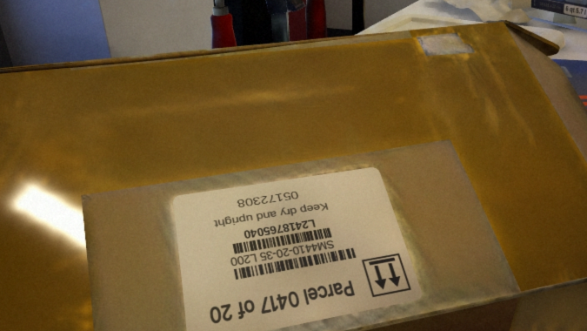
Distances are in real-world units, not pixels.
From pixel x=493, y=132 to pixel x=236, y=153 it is 10 cm.
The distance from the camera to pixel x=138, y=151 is 19 cm.
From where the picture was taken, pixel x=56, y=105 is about 19 cm away.
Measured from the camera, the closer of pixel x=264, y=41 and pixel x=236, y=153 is pixel x=236, y=153.
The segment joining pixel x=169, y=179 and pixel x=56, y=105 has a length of 5 cm.
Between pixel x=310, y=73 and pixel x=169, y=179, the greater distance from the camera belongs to pixel x=310, y=73.
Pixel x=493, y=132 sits 21 cm from the camera.
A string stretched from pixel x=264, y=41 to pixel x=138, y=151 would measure 54 cm.
